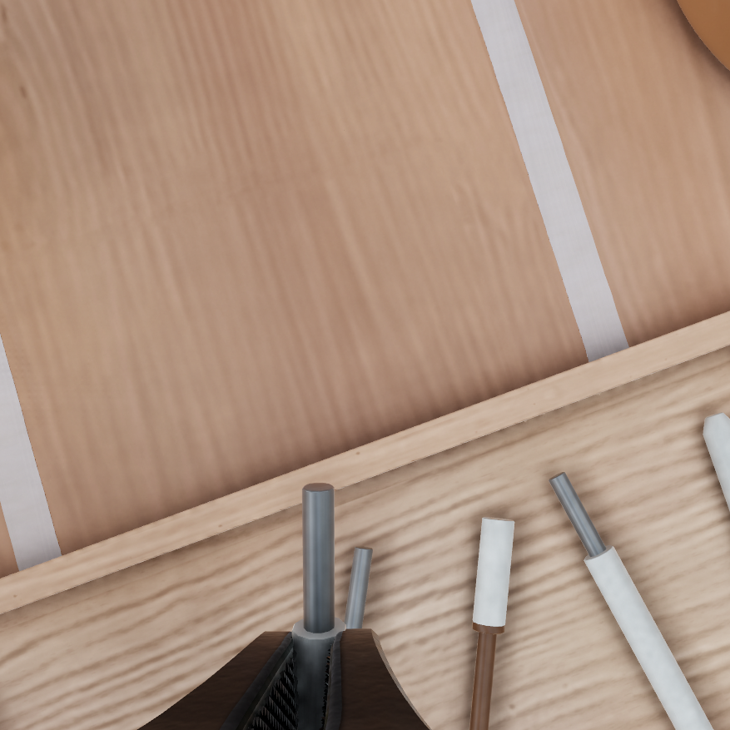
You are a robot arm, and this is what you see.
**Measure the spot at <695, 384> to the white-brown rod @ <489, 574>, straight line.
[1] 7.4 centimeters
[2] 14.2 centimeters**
1

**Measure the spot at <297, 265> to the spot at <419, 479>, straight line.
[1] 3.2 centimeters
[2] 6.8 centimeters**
2

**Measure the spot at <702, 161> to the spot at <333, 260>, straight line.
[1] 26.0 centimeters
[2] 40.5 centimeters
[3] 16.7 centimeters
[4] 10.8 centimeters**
4

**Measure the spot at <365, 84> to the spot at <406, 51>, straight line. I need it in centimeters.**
1.5 centimeters

